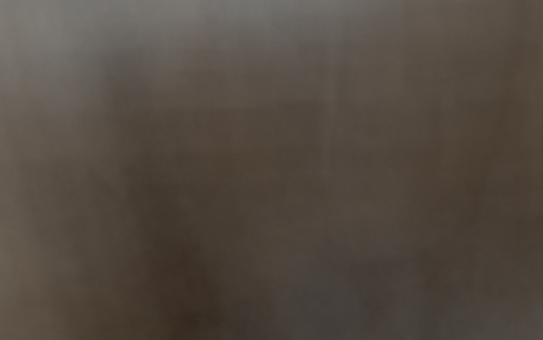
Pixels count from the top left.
What is the direct line distance between the point at (48, 267) and the point at (248, 318) in cm? Tell me briefly. -> Straight line: 2.7 cm.
In this photo, does the point at (466, 308) lie less than 4 cm from the point the shot was taken from? -> No
The point at (352, 118) is how far from the camera in cm? Answer in a sentence. -> The point at (352, 118) sits about 9.0 cm away.
